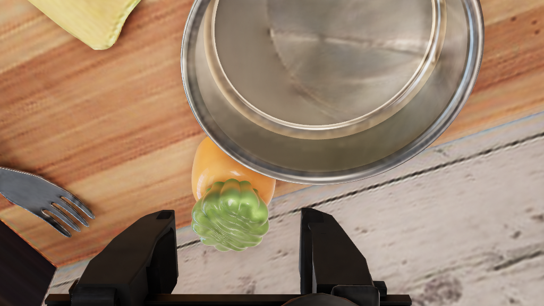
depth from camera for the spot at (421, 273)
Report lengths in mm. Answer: 172mm
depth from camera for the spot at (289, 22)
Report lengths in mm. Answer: 178mm
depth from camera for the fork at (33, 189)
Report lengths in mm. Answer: 227mm
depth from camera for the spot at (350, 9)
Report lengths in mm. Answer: 175mm
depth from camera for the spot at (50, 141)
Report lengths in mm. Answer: 213mm
